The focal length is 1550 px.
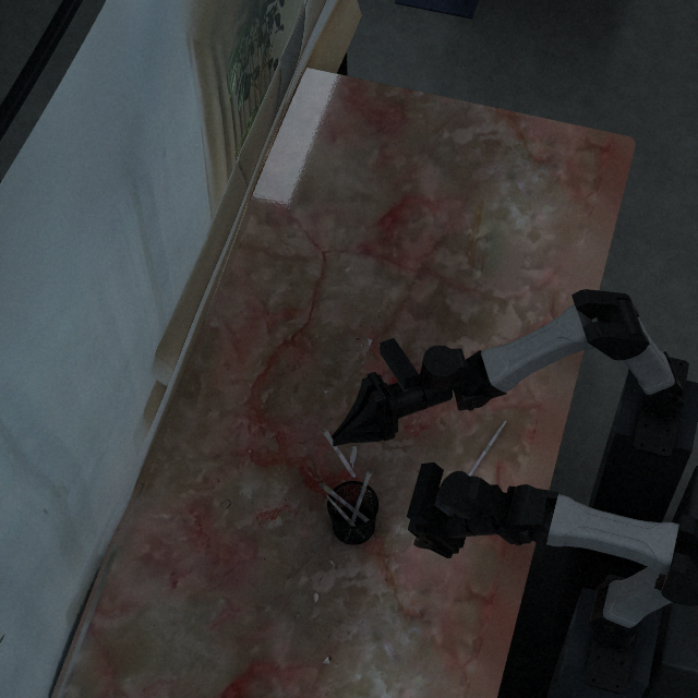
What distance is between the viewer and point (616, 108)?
4.066 meters

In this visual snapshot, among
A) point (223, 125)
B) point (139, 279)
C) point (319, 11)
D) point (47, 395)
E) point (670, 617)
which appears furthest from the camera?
point (319, 11)

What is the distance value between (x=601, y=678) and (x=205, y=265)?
973 millimetres

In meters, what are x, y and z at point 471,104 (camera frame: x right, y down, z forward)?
(0.251, -0.501, 3.167)

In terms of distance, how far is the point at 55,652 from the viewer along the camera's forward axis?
2.609 meters

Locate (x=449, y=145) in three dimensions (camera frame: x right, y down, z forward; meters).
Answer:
(0.203, -0.410, 3.119)

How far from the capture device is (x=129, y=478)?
267.8 centimetres

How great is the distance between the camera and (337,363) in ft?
9.481

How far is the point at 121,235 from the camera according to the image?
2.127 metres

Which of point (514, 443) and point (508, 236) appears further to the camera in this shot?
point (508, 236)

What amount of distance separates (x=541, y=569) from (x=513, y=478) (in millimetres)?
618

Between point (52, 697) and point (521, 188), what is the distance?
4.326 feet

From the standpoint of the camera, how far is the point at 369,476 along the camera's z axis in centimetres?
264.9

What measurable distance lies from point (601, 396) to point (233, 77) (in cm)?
153.7

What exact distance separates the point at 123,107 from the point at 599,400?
76.12 inches

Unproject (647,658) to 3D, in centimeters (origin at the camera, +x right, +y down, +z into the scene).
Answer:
(50.3, 52.2, 261.4)

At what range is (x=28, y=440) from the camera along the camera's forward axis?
207.2 cm

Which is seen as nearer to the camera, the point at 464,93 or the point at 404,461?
the point at 404,461

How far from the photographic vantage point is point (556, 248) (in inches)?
118.09

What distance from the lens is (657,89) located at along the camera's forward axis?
409.2 cm

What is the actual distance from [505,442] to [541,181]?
57.6 cm

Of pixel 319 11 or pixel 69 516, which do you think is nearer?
pixel 69 516

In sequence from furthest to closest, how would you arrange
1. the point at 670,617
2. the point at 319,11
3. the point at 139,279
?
the point at 319,11 > the point at 670,617 > the point at 139,279
